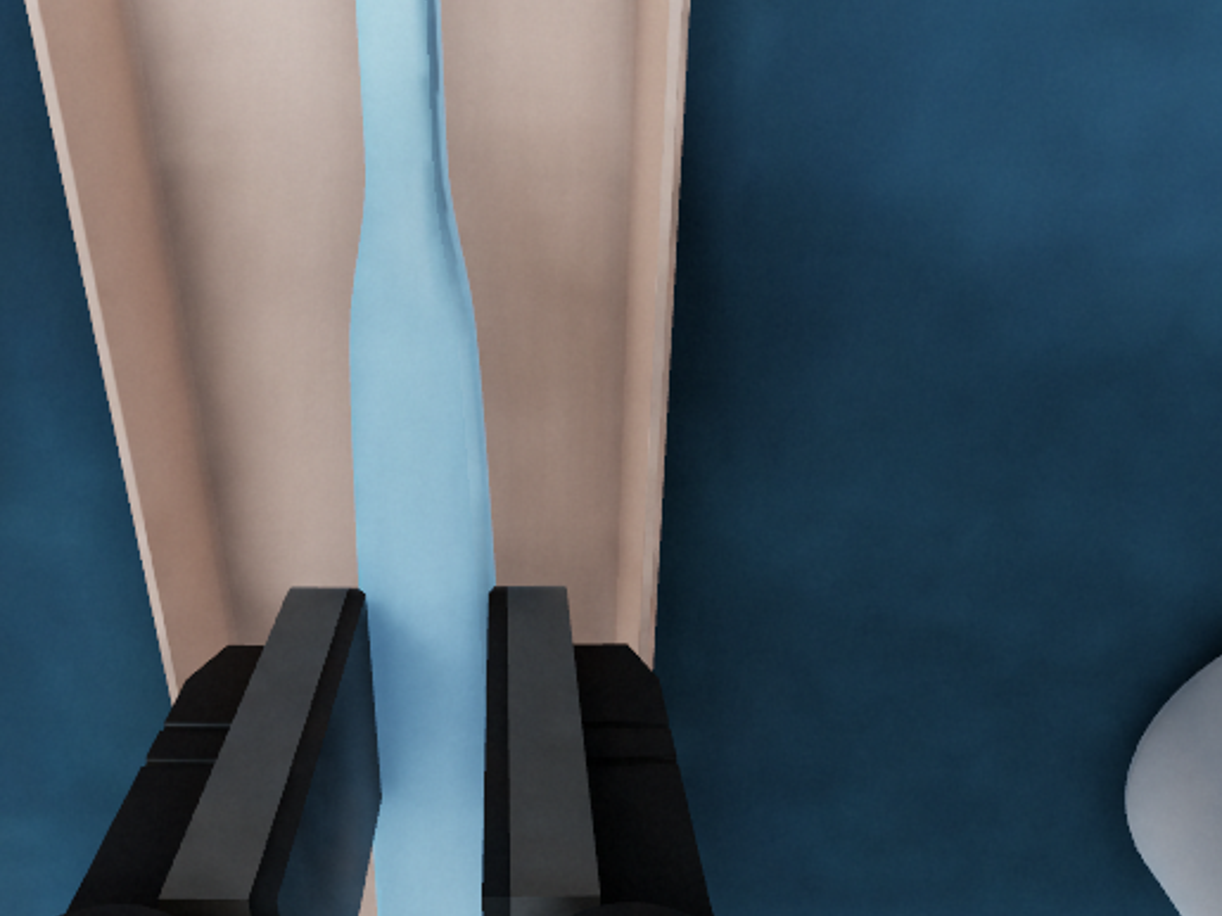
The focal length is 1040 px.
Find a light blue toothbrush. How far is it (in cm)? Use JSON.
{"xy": [430, 748], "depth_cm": 9.2}
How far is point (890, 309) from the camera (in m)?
0.107
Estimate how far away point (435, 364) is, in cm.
7.6
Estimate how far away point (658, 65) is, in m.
0.081
